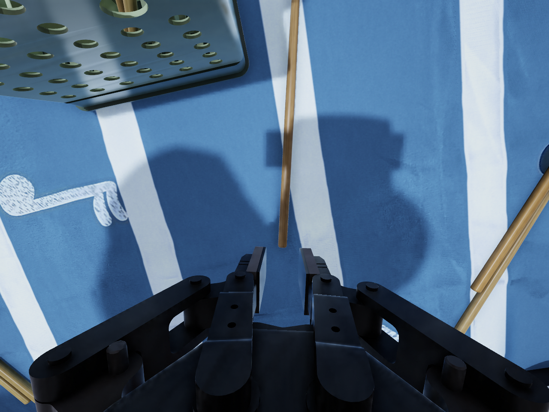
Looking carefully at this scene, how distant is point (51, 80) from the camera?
0.129 metres

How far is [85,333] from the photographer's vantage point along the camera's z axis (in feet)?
0.249

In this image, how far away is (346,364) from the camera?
58mm

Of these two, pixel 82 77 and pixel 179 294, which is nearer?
pixel 179 294

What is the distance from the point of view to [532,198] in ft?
0.638

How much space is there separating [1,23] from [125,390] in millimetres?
112

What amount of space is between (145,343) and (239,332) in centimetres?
3.5

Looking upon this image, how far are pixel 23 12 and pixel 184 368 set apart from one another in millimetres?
110

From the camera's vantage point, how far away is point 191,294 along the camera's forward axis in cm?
9.8

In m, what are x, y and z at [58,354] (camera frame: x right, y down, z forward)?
(-0.057, 0.039, 0.066)

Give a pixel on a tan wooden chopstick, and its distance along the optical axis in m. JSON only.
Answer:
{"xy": [288, 100], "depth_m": 0.180}

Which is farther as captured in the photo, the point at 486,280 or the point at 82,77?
the point at 486,280

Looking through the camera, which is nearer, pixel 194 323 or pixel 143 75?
pixel 194 323

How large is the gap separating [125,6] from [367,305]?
0.169 m

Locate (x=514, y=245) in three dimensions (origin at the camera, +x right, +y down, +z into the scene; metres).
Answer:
(0.192, 0.032, 0.201)

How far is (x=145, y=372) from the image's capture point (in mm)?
83

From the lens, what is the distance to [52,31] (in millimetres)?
86

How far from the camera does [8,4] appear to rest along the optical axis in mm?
87
